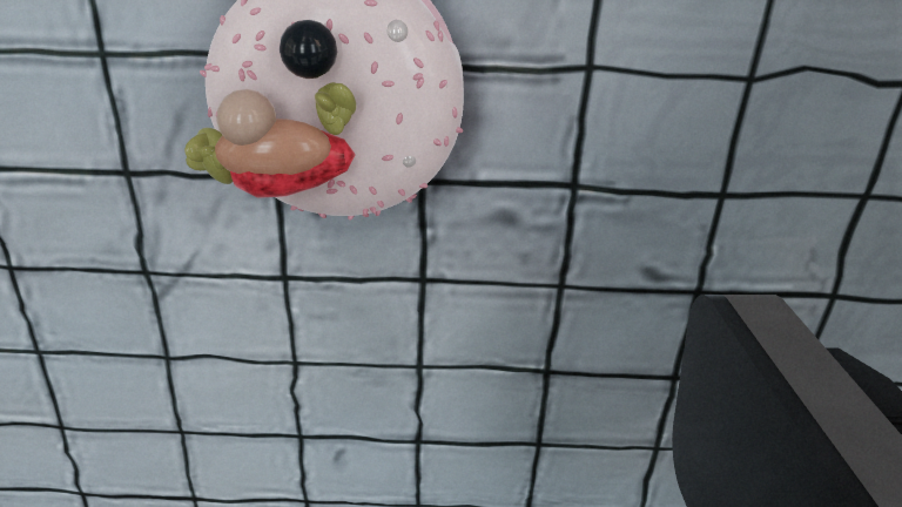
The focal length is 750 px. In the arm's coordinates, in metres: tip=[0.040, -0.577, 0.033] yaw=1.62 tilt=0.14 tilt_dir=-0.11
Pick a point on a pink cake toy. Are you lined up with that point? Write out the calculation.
Pink cake toy: pixel (321, 122)
Where the gripper would land: (380, 44)
Offset right in the picture ≈ -0.014 m
Offset up in the picture ≈ -0.017 m
Picture right, in the arm's axes = (cos(yaw), sin(yaw)) = (cos(1.62), sin(1.62)) = (-0.049, 0.999)
Picture up, in the arm's axes = (-sin(yaw), cos(yaw)) = (-0.999, -0.049)
Move = offset right × picture right + offset up × picture up = -0.014 × (-0.049, 0.999) + (-0.017) × (-0.999, -0.049) = (0.018, -0.013) m
Goal = tip + move = (0.040, -0.577) + (0.018, -0.013) = (0.058, -0.590) m
Distance to move = √(0.018² + (-0.013)²) = 0.022 m
Lined up (within 0.02 m)? 0.022 ≥ 0.02, so no
